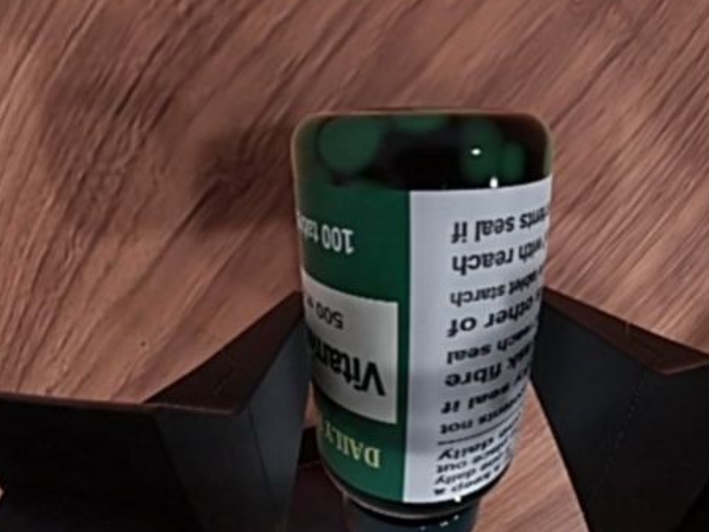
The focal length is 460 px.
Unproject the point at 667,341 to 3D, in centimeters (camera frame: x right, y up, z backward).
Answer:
(5.4, -1.3, -6.7)

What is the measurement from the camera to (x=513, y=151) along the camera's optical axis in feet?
0.209

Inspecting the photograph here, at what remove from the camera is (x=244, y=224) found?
0.150 meters

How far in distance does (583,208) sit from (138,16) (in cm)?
16.2

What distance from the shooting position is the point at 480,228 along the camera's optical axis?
6.6 cm

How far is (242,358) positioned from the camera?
7.2 cm

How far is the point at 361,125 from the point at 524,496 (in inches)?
8.95

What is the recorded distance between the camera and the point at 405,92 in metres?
0.133

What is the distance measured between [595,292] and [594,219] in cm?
3.1

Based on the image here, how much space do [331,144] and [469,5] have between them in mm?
90

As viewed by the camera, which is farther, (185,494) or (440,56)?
(440,56)

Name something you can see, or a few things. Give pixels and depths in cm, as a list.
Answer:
- pill bottle [423, 338]: 7.2 cm

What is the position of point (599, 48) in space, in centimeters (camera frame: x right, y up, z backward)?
(8.1, 7.1, -12.6)

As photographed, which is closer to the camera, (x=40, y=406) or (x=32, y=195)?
(x=40, y=406)

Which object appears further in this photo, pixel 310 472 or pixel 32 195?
pixel 310 472

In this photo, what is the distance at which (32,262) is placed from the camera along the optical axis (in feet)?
0.506

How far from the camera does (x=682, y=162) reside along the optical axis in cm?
14.2

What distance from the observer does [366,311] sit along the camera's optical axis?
0.241 feet
